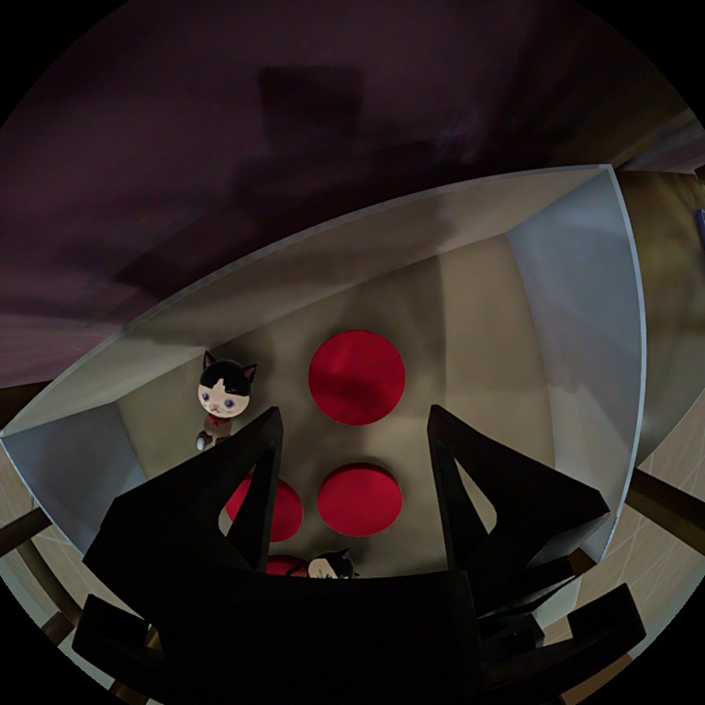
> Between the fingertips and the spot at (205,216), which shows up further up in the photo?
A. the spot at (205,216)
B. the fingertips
A
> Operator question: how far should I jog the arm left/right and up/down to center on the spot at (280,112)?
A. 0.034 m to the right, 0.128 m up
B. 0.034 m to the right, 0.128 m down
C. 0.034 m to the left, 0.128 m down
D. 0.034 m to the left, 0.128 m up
D
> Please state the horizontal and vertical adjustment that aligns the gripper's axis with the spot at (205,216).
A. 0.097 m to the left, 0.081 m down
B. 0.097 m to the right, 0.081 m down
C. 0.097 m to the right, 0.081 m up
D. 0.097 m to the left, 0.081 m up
D
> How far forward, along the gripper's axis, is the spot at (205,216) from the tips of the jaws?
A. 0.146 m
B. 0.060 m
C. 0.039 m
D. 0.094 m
D
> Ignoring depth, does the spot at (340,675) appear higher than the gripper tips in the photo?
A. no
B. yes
A
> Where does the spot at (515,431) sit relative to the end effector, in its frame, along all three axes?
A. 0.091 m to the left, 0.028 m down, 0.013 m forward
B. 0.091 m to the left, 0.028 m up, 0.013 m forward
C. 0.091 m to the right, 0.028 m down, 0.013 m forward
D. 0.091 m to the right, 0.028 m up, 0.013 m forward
C
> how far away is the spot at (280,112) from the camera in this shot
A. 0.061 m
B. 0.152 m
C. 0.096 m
C
